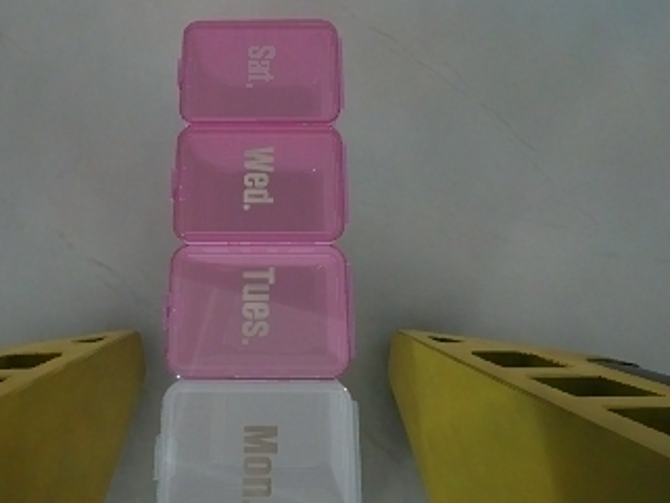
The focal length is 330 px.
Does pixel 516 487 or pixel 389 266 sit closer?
pixel 516 487

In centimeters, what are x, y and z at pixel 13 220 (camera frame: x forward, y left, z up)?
(7.9, 9.7, 0.9)

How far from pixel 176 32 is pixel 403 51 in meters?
0.07

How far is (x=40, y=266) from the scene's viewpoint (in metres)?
0.08

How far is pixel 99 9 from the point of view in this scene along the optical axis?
94mm

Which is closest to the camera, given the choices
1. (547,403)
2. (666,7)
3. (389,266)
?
(547,403)

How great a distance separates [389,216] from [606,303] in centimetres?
6.4

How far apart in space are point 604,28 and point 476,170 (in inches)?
2.66

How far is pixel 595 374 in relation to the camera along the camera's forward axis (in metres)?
0.06

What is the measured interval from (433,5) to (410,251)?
84 millimetres

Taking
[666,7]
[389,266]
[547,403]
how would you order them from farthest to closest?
[666,7]
[389,266]
[547,403]

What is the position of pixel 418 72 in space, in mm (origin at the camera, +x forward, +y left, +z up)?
(113, -23, 58)

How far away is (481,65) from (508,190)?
42mm

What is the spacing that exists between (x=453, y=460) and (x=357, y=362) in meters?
0.04

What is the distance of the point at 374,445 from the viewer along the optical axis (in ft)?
0.30

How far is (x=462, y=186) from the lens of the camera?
109mm

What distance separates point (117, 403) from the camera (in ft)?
0.20

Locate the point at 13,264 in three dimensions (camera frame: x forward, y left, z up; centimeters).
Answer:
(7.7, 9.4, -0.4)

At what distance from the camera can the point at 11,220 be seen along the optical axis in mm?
78

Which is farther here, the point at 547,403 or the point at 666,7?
the point at 666,7

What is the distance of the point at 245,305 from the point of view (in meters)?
0.07

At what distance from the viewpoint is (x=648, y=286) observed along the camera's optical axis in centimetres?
11.6
